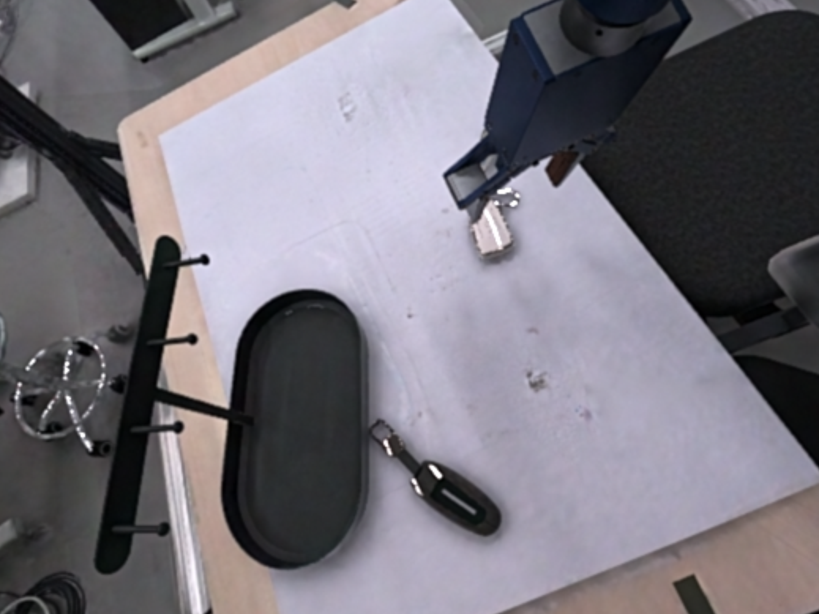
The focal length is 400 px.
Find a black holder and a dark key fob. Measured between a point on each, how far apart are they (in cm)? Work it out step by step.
Black holder: at (287, 523), depth ≈ 42.5 cm
Dark key fob: at (485, 521), depth ≈ 37.2 cm
Offset in the image plane ≈ 19.8 cm
Depth offset = 42.5 - 37.2 = 5.3 cm
Total distance = √(offset in the image plane² + depth offset²) = √(19.8² + 5.3²) = 20.5 cm
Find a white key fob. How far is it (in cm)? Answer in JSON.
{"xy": [501, 239], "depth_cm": 45.5}
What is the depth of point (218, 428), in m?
0.503
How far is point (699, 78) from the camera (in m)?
0.696
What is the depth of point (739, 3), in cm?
121.6
